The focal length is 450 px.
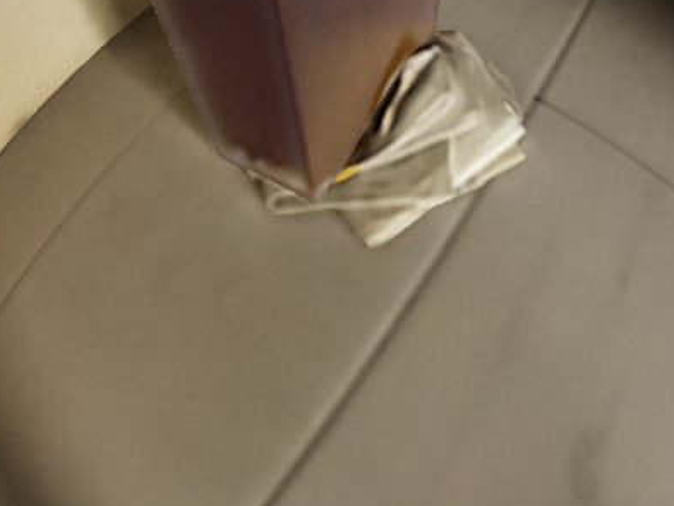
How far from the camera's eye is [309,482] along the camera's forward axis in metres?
0.145

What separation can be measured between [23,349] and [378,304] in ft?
0.527

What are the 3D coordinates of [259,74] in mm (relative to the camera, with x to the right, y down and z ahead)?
(-23, -53, 126)

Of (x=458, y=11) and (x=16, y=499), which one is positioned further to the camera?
(x=458, y=11)

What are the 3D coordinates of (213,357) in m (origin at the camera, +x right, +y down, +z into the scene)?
(-0.047, 0.040, 0.164)

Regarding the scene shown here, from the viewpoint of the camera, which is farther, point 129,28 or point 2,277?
point 129,28

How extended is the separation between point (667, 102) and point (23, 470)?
389 millimetres

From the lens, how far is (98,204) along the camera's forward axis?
195 mm

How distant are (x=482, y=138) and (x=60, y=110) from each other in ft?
0.763

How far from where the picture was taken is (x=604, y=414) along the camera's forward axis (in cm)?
14.8

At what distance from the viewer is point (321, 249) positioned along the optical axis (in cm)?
18.0

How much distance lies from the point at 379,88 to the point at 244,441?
0.486 ft

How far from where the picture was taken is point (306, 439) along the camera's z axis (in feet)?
0.495

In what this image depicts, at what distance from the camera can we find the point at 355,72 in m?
0.150

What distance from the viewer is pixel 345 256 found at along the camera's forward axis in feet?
0.585

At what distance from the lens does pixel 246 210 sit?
0.189 m

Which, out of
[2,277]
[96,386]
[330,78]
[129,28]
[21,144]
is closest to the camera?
[330,78]
